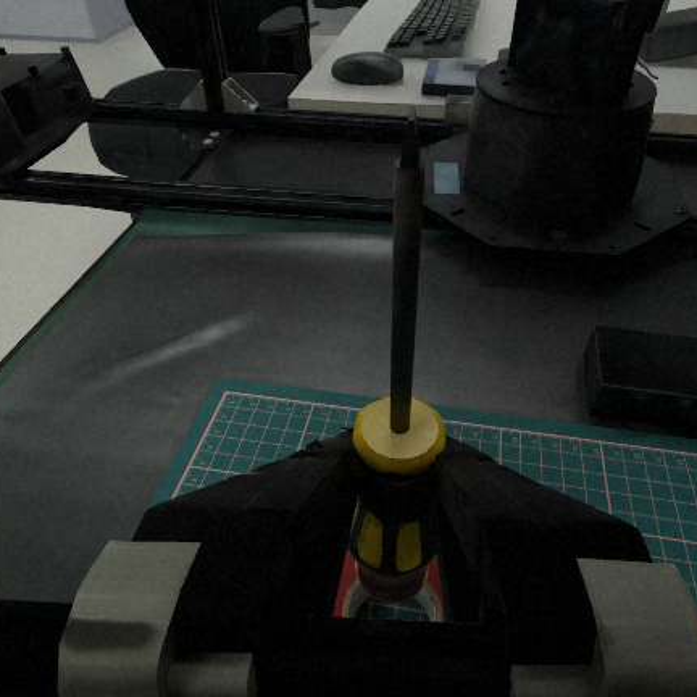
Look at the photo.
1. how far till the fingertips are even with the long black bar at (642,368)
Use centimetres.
Approximately 13.5 cm.
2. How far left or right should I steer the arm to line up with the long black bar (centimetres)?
Right 12.7 cm.
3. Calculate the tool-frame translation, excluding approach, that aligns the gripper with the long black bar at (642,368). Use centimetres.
Right 12.7 cm and down 3.7 cm.
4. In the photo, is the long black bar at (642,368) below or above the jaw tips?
Above.
